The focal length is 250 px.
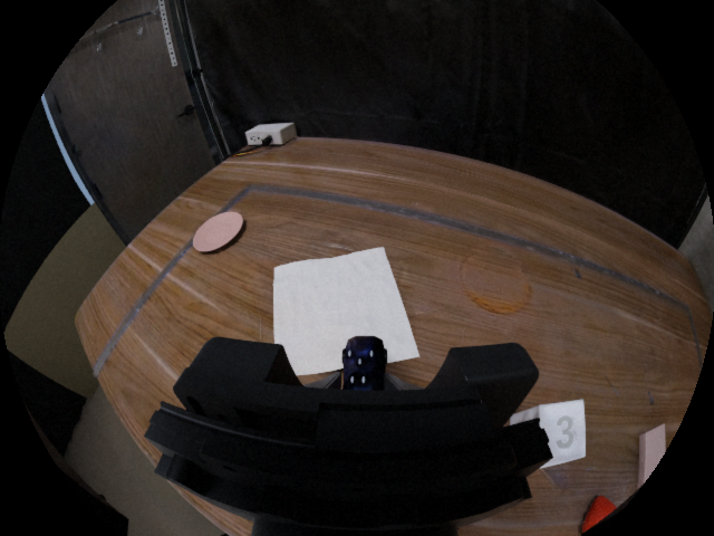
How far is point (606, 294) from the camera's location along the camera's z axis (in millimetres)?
240

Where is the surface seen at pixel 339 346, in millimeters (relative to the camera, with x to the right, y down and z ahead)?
(-17, 77, 235)

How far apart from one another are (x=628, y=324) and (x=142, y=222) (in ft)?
7.190

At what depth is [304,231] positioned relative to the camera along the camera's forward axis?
0.355m

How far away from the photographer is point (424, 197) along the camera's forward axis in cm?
39.5

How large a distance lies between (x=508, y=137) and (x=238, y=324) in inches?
23.99

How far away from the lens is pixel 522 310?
246 millimetres

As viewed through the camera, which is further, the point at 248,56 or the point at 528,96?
the point at 248,56

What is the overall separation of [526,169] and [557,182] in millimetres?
91

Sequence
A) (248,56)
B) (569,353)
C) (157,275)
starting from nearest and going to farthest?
(569,353) → (157,275) → (248,56)

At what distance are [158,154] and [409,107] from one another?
1704mm

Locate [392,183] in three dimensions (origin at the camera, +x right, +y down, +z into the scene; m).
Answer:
(0.063, -0.152, 0.426)

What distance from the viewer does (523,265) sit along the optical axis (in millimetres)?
289

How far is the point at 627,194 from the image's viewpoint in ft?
1.108

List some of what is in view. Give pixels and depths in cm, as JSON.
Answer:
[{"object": "white box", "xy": [269, 133], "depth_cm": 57.5}, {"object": "pink disc", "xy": [206, 241], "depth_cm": 35.8}]

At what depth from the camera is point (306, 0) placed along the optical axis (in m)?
0.305

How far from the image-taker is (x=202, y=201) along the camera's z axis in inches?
17.79

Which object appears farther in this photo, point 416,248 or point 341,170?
point 341,170
